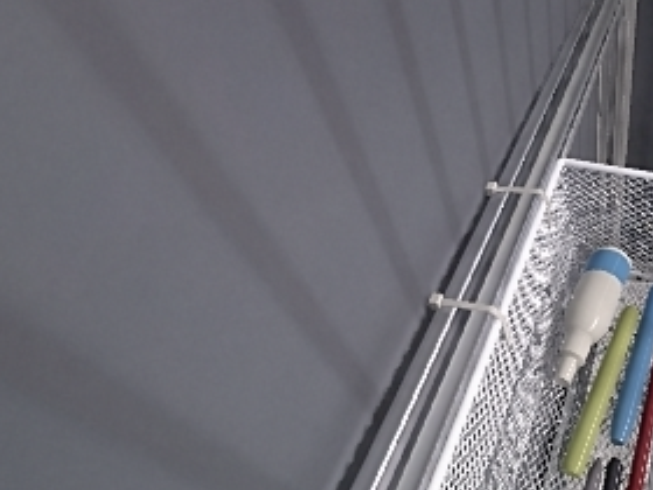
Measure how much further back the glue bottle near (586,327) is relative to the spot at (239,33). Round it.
Roughly 12 cm farther from the camera.
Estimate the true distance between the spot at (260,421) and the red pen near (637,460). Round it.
Best guess: 22 cm.
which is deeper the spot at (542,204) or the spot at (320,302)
The spot at (542,204) is further away.
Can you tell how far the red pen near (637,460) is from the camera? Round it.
Looks like 21 cm.
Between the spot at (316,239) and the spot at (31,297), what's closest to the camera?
The spot at (31,297) is closest.
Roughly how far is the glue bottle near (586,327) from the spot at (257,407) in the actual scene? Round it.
~22 cm
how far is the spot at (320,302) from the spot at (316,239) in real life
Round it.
I'd say 2 cm.
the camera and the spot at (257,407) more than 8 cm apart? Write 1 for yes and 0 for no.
1
